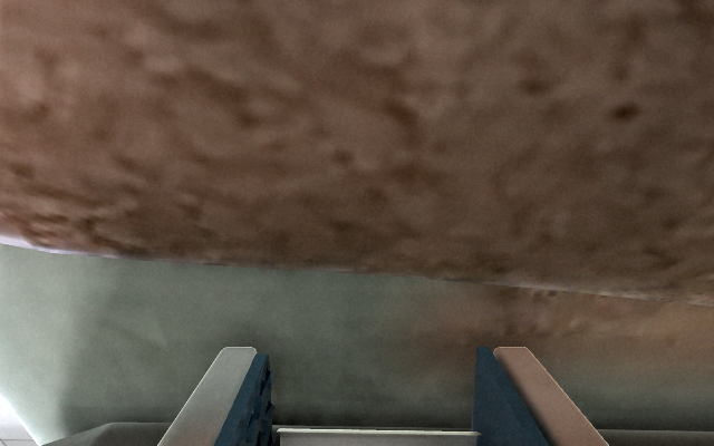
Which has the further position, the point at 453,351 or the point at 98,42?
the point at 453,351

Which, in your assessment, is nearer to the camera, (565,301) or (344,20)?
(344,20)

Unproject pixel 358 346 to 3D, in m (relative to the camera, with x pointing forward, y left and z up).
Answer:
(0.078, 0.000, -0.023)

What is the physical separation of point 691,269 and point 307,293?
5.9cm

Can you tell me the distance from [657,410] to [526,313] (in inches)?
1.82

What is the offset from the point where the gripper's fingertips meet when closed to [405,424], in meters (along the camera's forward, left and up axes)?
(0.021, -0.008, -0.015)

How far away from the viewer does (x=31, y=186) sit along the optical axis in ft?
0.175

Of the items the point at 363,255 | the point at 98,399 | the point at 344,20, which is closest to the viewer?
the point at 344,20

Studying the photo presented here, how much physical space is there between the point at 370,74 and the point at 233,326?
52 mm

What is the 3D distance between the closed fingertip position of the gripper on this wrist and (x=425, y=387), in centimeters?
1.8

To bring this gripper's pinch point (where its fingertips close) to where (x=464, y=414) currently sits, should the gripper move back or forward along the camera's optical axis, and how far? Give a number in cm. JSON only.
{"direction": "forward", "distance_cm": 1.9}

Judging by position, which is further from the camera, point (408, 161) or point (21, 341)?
point (21, 341)

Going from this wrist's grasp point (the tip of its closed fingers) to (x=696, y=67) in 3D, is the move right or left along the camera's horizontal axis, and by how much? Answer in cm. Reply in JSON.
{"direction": "right", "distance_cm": 3.3}

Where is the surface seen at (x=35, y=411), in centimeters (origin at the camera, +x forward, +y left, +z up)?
(9.3, 7.3, -4.3)

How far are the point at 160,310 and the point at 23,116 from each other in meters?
0.038

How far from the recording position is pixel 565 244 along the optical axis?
0.059 metres

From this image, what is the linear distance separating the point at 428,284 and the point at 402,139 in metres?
0.030

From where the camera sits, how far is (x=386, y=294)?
0.071 metres

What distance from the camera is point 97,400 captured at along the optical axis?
0.088 m

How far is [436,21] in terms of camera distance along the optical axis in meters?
0.041

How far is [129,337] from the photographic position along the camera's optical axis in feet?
0.252

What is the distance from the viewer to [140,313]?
7.4 centimetres

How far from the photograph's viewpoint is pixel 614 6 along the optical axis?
40mm

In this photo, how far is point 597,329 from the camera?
76mm

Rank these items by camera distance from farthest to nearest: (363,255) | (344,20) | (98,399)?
(98,399)
(363,255)
(344,20)

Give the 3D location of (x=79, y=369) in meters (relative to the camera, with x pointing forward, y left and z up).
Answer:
(0.082, 0.055, -0.029)
